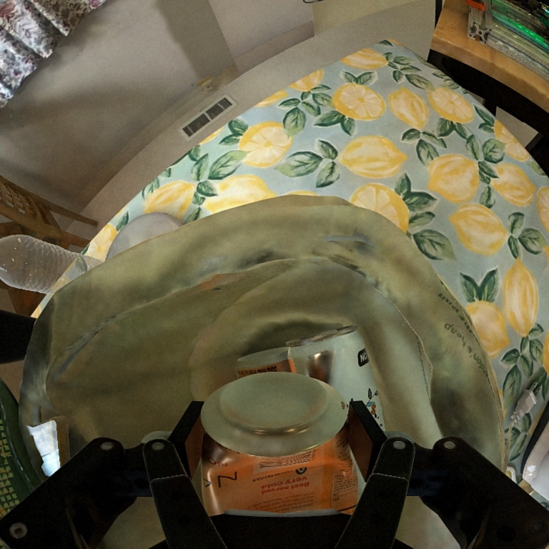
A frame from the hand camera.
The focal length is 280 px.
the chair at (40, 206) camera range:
0.913 metres.
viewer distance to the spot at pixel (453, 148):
0.297 metres.
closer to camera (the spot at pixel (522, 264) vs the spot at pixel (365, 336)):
The spot at pixel (365, 336).
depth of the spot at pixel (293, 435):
0.089 metres.
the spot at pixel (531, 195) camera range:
0.264 metres.
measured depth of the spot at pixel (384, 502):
0.048 metres.
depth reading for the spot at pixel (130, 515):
0.082 metres.
